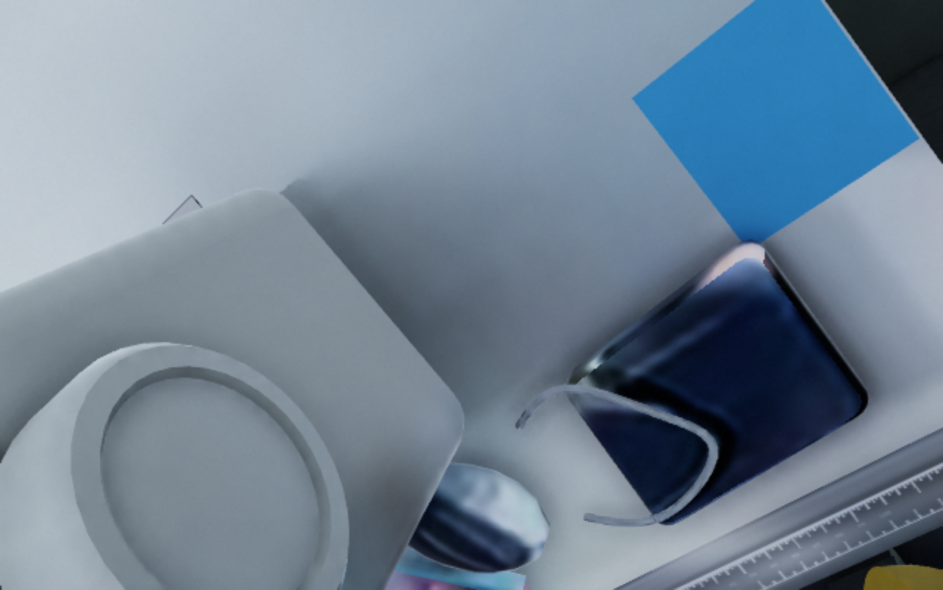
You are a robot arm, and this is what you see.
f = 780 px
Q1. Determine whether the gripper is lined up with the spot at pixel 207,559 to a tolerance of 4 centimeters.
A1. No

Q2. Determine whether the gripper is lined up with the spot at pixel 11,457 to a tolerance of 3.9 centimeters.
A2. No

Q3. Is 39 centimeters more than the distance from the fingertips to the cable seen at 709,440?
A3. Yes

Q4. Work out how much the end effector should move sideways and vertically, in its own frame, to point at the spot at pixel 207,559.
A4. Left: 4.8 centimeters, then down: 4.3 centimeters

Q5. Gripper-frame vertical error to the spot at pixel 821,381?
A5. Down: 7.7 centimeters

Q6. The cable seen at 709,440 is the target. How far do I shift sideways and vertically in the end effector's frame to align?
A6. Right: 10.5 centimeters, then down: 10.5 centimeters

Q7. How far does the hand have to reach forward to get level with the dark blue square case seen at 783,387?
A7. 18.1 centimeters

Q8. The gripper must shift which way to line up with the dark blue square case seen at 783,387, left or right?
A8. Right

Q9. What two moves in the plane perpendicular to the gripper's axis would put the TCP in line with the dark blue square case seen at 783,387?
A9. Right: 12.9 centimeters, then down: 8.1 centimeters

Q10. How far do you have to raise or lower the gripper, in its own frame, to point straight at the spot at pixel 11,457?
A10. Down: 2.3 centimeters

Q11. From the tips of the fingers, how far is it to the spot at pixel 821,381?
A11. 24.0 centimeters

